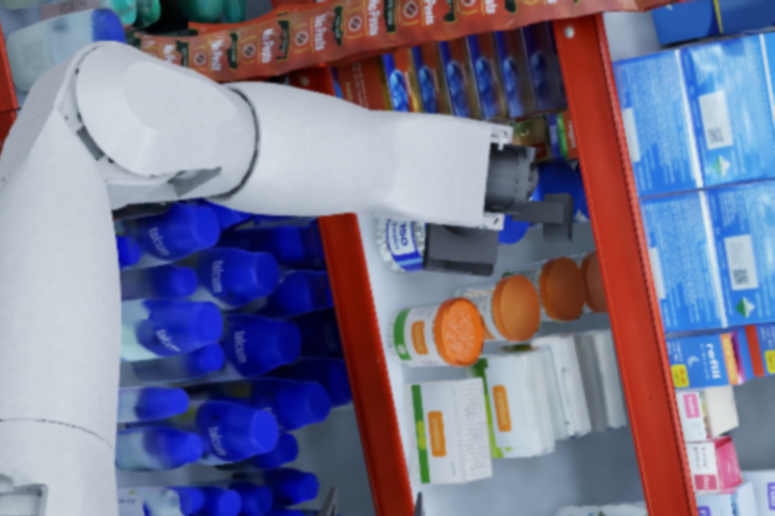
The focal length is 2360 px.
- Give your best guess for how wide the cotton swab box near (464,430) is. Measure in meters. Answer in JSON.
- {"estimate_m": 0.08}
